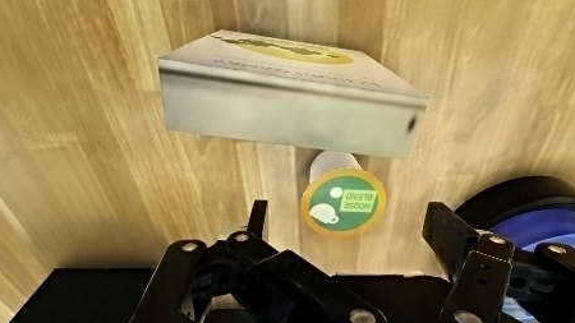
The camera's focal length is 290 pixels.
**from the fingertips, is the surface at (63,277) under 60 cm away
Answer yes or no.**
Yes.

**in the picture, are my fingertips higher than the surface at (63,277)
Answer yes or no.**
Yes.

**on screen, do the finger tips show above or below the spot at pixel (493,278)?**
Above.

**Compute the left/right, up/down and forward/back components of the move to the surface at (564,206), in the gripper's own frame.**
Right 15.6 cm, then down 1.1 cm, then forward 2.5 cm.

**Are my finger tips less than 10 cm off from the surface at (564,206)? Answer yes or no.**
No.

